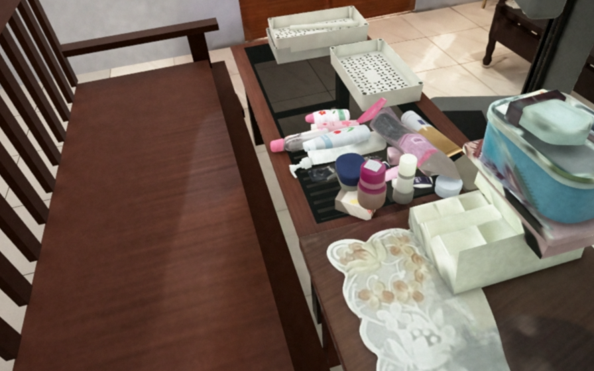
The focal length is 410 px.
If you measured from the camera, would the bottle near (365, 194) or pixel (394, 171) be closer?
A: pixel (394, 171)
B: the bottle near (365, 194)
B
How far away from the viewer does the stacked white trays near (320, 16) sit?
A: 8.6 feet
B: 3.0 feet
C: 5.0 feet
C
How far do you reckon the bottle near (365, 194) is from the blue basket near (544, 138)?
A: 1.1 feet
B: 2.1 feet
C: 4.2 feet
A
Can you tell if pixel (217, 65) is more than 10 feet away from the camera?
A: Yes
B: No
B
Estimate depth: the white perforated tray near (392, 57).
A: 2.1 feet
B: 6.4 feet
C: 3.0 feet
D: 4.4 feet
D
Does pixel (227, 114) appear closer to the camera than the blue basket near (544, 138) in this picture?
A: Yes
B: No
B
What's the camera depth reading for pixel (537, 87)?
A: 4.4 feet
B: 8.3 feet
A
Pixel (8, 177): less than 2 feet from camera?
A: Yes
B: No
B
